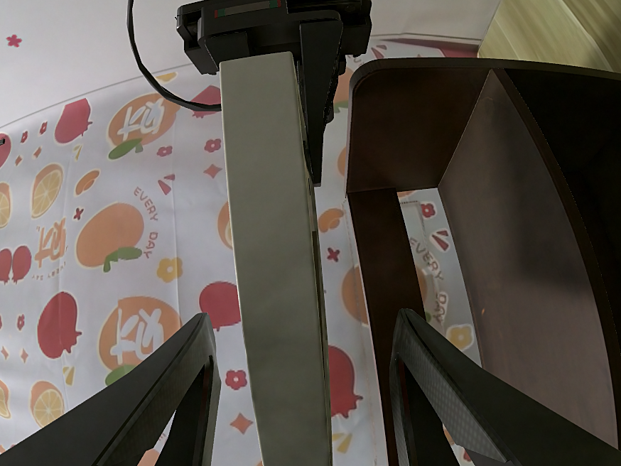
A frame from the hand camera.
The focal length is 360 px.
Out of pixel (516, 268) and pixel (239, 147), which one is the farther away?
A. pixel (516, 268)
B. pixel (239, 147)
A
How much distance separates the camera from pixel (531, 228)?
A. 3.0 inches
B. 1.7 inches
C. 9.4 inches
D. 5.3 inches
C
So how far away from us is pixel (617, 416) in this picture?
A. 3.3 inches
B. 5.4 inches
B
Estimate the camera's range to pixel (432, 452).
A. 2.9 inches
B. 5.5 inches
A
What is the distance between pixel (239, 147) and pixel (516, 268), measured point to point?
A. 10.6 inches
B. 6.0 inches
A
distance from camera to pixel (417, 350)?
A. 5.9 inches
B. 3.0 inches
B
